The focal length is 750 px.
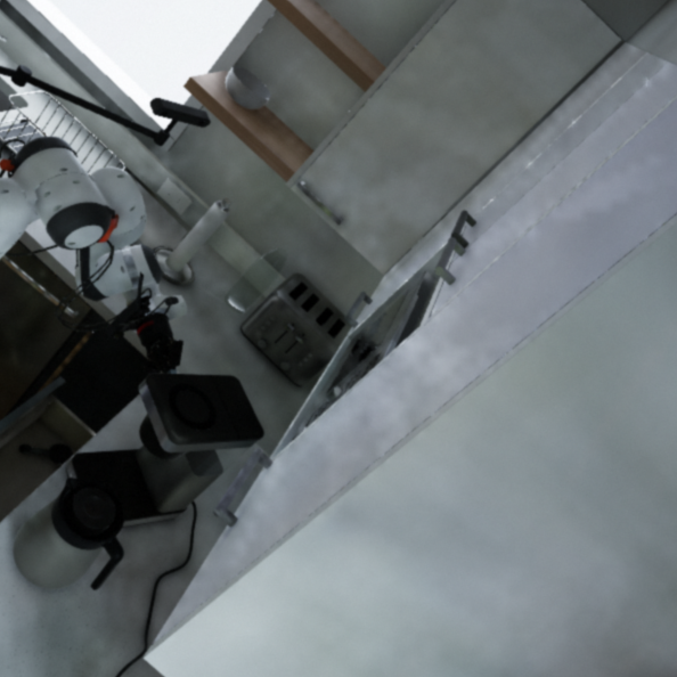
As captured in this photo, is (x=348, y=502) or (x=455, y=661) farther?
(x=455, y=661)

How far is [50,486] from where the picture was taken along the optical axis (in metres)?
1.645

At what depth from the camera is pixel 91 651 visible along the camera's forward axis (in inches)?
58.25

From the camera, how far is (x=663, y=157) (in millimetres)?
764

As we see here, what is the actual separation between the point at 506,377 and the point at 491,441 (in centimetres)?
7.0

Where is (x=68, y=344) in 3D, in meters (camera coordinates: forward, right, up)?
(2.236, -0.791, -0.015)

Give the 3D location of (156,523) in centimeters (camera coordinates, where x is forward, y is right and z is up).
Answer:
(176.9, -41.7, -42.3)

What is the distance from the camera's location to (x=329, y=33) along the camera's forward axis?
2111 millimetres

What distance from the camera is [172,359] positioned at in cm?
170.6

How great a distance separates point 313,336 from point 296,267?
14.79 inches

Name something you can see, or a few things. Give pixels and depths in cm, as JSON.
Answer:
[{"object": "toaster", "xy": [298, 331], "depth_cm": 240.8}, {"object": "cabinet door", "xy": [532, 49], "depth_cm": 191.7}]

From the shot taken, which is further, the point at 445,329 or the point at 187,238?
the point at 187,238

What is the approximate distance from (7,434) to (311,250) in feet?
4.019

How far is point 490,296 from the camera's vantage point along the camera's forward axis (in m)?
0.924

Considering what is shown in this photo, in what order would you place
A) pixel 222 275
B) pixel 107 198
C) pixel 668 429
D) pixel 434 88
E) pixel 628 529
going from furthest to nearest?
1. pixel 222 275
2. pixel 434 88
3. pixel 107 198
4. pixel 628 529
5. pixel 668 429

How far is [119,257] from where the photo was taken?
169.3cm

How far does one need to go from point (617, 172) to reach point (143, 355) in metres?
1.599

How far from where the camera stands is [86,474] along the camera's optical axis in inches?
65.80
